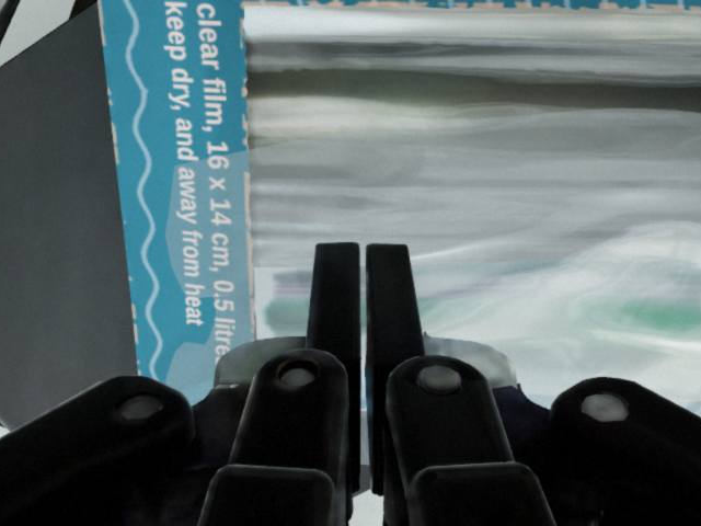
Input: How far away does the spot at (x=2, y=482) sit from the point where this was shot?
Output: 10.0 cm
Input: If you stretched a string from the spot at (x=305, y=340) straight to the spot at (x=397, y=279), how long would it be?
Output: 1.8 cm
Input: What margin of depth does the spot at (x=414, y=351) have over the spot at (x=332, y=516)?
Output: 3.3 cm
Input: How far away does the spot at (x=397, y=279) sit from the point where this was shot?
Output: 14.6 cm
